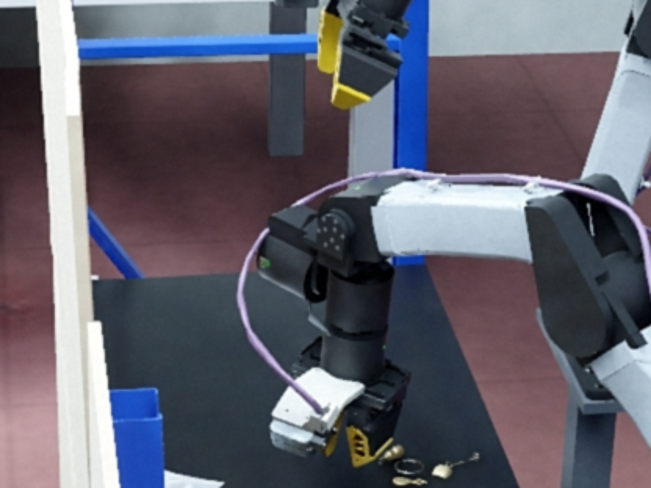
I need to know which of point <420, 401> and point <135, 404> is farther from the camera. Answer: point <420, 401>
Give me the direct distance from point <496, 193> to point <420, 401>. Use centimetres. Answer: 48 cm
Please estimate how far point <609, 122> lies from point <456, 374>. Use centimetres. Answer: 31 cm
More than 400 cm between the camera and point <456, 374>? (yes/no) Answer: no
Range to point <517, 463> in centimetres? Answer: 361 cm
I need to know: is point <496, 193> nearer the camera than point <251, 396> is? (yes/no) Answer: yes
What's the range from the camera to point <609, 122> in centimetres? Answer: 221 cm
